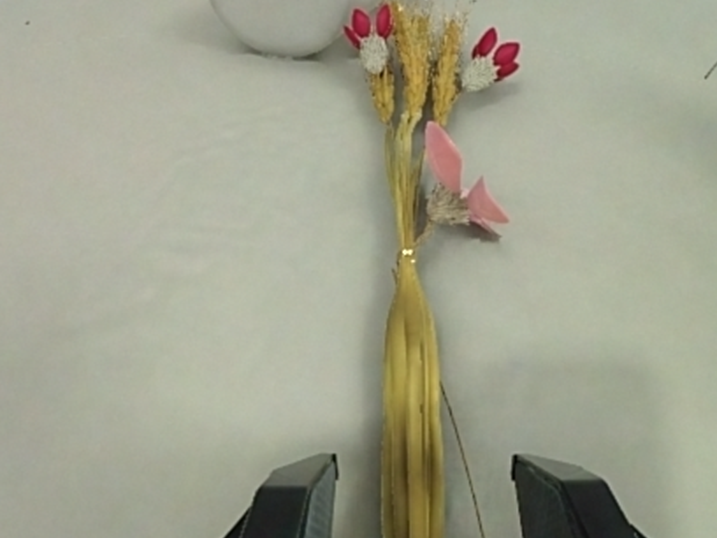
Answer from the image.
What's the 3D distance the yellow flower bouquet near (x=424, y=486) to pixel (x=506, y=185) (cm)? A rough figure will do. About 12 cm, straight-line.
Pixel (x=575, y=201) closer than the yellow flower bouquet near (x=424, y=486)? Return a boolean. false
Pixel (x=642, y=493) vs pixel (x=586, y=64): is the first one farther from the camera? Return a boolean. false
Relative to the camera, is pixel (x=506, y=185) nearer than pixel (x=171, y=108)? Return a boolean. true
What is the depth value of pixel (x=69, y=78) (cm)? A rough figure will do. Maybe 28 cm.
Has pixel (x=146, y=510) got more than 27 cm of space between it and the camera? Return a boolean. false
